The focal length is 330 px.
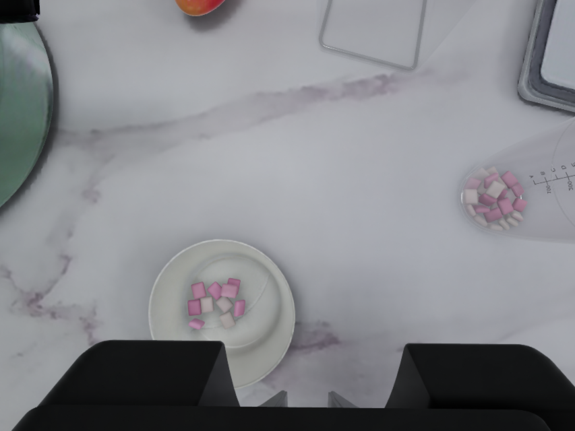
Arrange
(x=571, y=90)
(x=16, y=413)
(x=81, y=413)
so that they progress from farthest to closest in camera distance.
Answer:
(x=16, y=413) → (x=571, y=90) → (x=81, y=413)

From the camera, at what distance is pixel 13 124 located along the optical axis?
0.293 meters

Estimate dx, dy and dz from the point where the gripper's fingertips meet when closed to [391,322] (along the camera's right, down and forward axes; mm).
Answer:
(92, 23, 172)

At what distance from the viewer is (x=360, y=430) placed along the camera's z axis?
0.112 ft

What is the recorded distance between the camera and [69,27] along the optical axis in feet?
1.124

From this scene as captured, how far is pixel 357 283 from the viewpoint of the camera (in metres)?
0.321

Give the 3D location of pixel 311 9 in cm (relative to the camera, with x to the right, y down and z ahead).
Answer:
(2.4, -20.7, 33.5)

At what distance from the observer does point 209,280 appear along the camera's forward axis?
32.4 cm

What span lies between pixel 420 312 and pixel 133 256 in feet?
0.925

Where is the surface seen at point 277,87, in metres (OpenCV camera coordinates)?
(-0.009, -0.127, 0.333)

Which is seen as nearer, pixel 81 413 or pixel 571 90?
pixel 81 413

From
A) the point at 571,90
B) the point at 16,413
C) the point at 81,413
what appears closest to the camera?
the point at 81,413

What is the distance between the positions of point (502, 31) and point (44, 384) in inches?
22.17

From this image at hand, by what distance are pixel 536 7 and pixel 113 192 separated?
1.510ft

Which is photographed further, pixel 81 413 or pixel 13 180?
pixel 13 180

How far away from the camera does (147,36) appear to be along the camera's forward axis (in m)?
0.340

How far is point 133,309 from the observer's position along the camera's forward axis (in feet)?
1.073

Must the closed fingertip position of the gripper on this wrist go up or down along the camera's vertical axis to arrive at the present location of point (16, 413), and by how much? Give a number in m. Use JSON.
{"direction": "down", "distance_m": 0.105}

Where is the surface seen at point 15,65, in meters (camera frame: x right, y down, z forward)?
(-0.226, -0.125, 0.291)

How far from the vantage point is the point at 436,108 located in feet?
1.070

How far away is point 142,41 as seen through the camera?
34.0 cm

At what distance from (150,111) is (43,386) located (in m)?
0.280

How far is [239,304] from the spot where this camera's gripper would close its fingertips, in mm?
173

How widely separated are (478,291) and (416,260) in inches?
2.65

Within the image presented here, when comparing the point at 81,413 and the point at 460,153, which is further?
the point at 460,153

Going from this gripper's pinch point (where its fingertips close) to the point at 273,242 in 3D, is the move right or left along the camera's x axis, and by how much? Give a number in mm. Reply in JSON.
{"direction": "left", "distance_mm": 22}

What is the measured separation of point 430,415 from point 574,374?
1.315 ft
